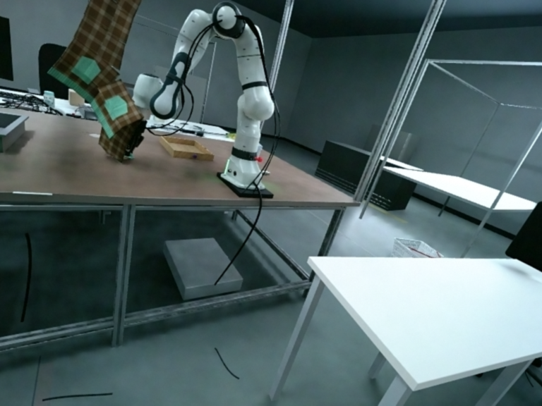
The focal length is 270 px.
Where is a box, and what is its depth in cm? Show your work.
Pixel: (197, 151)
Endpoints: (163, 145), (212, 152)
Apparent size = √((212 − 163)² + (152 − 145)²) = 49 px
Physical size ≈ 28.8 cm
Depth = focal length × physical size ÷ apparent size = 270 × 28.8 ÷ 49 = 158.7 cm
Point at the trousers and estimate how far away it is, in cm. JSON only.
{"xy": [90, 51], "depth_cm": 96.9}
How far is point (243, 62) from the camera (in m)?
1.088
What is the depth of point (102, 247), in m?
1.771
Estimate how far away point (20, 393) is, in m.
0.939
